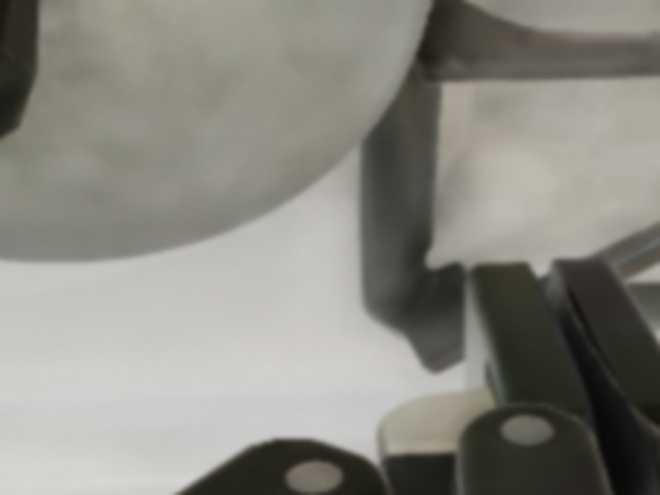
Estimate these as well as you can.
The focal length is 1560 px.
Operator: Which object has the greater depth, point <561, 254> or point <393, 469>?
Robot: Point <561, 254>.
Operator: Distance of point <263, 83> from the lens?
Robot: Around 0.293 m.
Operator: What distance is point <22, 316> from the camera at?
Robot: Around 0.400 m.
